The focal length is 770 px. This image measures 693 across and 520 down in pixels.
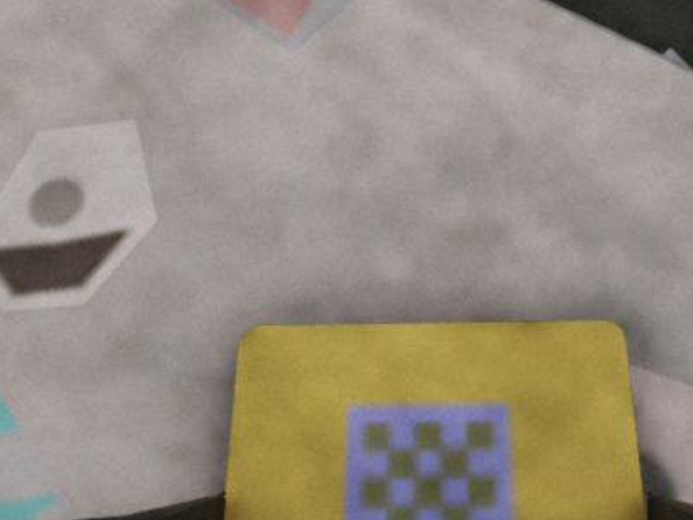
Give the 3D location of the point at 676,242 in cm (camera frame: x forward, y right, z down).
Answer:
(16.9, 7.6, -0.4)

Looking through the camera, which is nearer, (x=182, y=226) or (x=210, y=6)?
(x=182, y=226)

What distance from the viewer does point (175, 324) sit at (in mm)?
178

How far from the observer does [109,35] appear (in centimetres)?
21.3

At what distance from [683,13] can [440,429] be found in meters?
0.152

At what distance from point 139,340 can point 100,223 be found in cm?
3.2

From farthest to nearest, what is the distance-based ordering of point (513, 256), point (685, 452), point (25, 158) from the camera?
1. point (25, 158)
2. point (513, 256)
3. point (685, 452)

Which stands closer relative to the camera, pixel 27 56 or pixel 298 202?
pixel 298 202

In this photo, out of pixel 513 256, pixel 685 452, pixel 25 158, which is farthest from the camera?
pixel 25 158

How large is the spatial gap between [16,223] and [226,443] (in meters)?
0.075

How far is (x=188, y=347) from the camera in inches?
6.89

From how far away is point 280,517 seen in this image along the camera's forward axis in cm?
14.5

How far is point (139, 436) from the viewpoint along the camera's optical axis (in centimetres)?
16.9

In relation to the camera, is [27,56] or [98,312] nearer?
[98,312]

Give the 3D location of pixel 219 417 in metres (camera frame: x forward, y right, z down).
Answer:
(0.168, -0.026, 0.033)

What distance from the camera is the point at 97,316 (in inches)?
7.12

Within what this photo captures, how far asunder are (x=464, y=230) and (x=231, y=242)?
0.054 meters

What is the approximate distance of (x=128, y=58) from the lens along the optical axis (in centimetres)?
20.9

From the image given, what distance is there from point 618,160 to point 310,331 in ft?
0.278

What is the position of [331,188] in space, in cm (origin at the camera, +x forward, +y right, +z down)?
(18.6, -0.3, -1.7)

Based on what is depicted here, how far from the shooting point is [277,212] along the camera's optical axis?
185 millimetres

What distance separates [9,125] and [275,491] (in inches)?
4.69

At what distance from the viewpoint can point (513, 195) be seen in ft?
0.589
